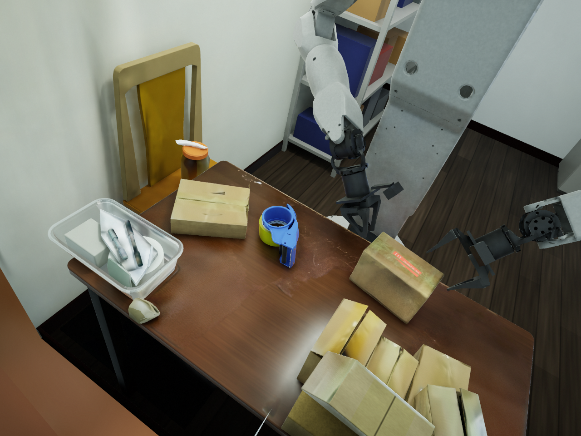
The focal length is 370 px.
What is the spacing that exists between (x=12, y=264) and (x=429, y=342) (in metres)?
1.220

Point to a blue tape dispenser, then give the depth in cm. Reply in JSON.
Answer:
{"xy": [288, 246], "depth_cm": 88.2}

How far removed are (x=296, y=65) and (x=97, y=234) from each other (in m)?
1.693

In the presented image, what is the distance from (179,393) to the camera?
4.561 feet

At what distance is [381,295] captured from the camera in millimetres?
897

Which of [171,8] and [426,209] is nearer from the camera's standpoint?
[171,8]

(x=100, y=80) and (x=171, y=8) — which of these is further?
(x=171, y=8)

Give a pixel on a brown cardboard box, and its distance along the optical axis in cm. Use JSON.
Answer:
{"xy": [385, 273], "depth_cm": 85.6}

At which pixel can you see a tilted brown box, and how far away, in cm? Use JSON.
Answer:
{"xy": [362, 401], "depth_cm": 53.4}

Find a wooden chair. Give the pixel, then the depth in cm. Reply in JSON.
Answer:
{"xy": [160, 135], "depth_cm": 136.5}

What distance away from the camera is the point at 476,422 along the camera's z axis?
0.593 metres

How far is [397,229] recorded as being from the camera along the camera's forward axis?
42.10 inches

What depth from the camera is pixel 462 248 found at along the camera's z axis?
225.9 centimetres

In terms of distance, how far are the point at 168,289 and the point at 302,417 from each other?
1.293ft

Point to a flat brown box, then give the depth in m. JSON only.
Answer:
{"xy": [222, 213], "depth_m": 0.950}

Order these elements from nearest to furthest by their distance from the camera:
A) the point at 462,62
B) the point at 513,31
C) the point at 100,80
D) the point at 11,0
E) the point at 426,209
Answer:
the point at 513,31 → the point at 462,62 → the point at 11,0 → the point at 100,80 → the point at 426,209

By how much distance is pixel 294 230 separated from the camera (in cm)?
92.1

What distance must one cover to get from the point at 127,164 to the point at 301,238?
694 millimetres

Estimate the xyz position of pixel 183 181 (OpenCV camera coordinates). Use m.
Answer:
(-0.288, -0.098, 1.005)

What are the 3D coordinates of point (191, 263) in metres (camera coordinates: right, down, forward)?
(-0.236, 0.108, 0.889)

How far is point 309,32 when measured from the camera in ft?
3.335

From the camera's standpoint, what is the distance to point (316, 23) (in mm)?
1024
